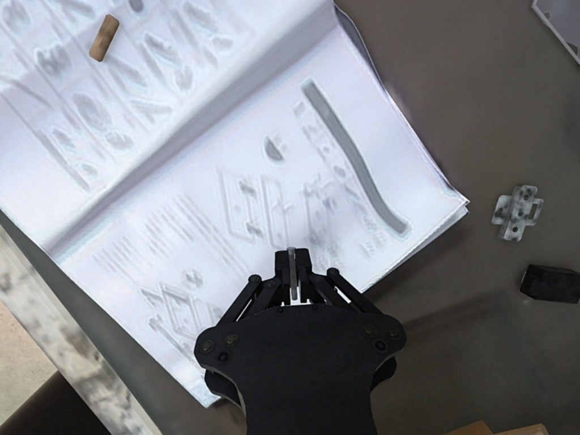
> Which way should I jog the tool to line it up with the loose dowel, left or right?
left
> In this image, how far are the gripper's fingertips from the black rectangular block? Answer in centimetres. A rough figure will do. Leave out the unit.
23
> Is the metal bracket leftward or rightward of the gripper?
right
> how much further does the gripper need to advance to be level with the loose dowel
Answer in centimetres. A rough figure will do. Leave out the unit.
8
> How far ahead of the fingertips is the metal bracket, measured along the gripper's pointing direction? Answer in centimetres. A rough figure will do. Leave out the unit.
4
